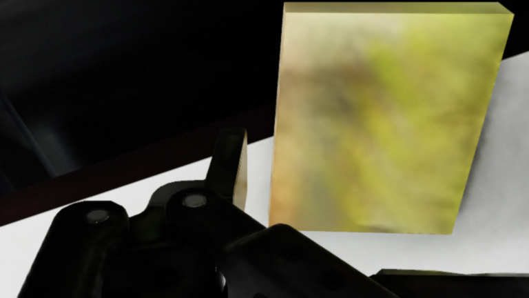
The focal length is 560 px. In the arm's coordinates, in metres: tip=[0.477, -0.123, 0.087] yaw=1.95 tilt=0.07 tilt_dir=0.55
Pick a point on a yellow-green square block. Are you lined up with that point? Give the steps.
Yellow-green square block: pixel (384, 110)
Going straight down, the gripper lands at: (373, 97)
Offset right in the image ≈ 0.004 m
Offset up in the image ≈ -0.005 m
Image right, in the arm's axes = (cos(yaw), sin(yaw)) = (cos(1.95), sin(1.95)) = (-0.370, 0.929)
Image up, in the arm's axes = (-sin(yaw), cos(yaw)) = (-0.929, -0.370)
Move = offset right * image right + offset up * image up = 0.004 * (-0.370, 0.929) + (-0.005) * (-0.929, -0.370) = (0.003, 0.006) m
New position = tip + move = (0.477, -0.123) + (0.003, 0.006) = (0.480, -0.117) m
Length of the move = sqrt(0.003^2 + 0.006^2) = 0.007 m
Lined up (within 0.02 m)? 0.007 < 0.02, so yes
